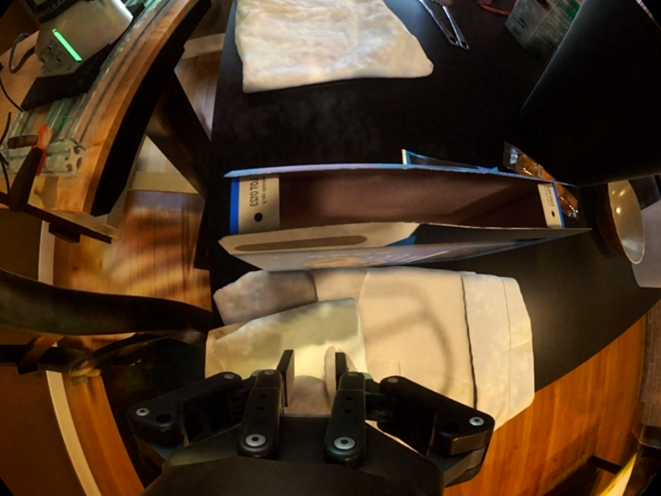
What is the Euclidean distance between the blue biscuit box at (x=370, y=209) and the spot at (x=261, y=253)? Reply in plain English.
In the real scene, the blue biscuit box at (x=370, y=209) and the spot at (x=261, y=253) are separated by 13.0cm, point to point.
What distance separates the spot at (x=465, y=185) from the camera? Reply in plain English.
The camera sees the spot at (x=465, y=185) at a depth of 16.4cm.
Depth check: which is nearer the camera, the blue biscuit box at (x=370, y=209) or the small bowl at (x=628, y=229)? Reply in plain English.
The blue biscuit box at (x=370, y=209) and the small bowl at (x=628, y=229) differ in depth, and the closer of them is the blue biscuit box.
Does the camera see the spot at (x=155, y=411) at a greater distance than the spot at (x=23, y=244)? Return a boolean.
false
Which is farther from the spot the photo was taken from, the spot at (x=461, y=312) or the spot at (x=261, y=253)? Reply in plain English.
Between the spot at (x=461, y=312) and the spot at (x=261, y=253), the object deeper in the scene is the spot at (x=461, y=312).
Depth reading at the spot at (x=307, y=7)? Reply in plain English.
In camera coordinates, the spot at (x=307, y=7) has a depth of 31.9cm.
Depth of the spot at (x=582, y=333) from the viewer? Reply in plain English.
In camera coordinates, the spot at (x=582, y=333) has a depth of 28.0cm.
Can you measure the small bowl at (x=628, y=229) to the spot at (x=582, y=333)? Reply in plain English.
Going straight from the small bowl at (x=628, y=229) to the spot at (x=582, y=333) covers 24.0cm.
